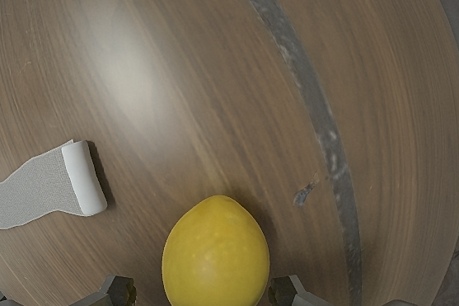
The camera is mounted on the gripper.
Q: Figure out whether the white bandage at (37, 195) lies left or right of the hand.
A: Left
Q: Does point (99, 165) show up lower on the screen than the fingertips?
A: No
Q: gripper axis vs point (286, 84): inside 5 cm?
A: No
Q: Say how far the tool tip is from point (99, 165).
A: 9.9 cm
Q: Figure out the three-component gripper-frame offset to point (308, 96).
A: Right by 6.6 cm, up by 10.7 cm, forward by 3.4 cm
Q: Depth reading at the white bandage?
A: 13.3 cm
